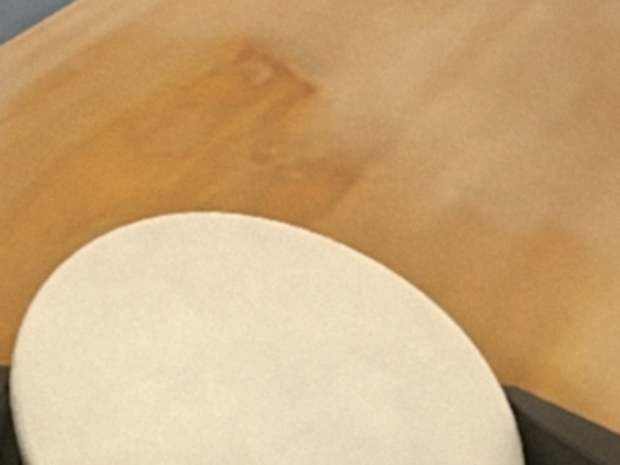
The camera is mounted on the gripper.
<question>depth from camera for the white cylinder at x=315, y=402
In centimeters, please.</question>
<answer>Approx. 9.9 cm</answer>
<question>depth from camera for pixel x=129, y=153
In centimeters, please.</question>
<answer>Approx. 14.6 cm</answer>
<question>depth from camera for pixel x=41, y=381
In centimeters, please.</question>
<answer>Approx. 9.3 cm</answer>
<question>depth from camera for pixel x=187, y=120
In centimeters, please.</question>
<answer>Approx. 15.4 cm</answer>
<question>depth from camera for pixel x=137, y=253
In centimeters, please.</question>
<answer>Approx. 10.8 cm</answer>
<question>depth from camera for pixel x=615, y=372
In centimeters, please.</question>
<answer>Approx. 13.4 cm</answer>
<question>Can you estimate how far the white cylinder at x=315, y=402 is from pixel x=41, y=381? In centimeters, please.</question>
<answer>Approx. 3.3 cm</answer>
<question>Quick one: depth of pixel x=208, y=32? In centimeters, please.</question>
<answer>Approx. 17.1 cm</answer>
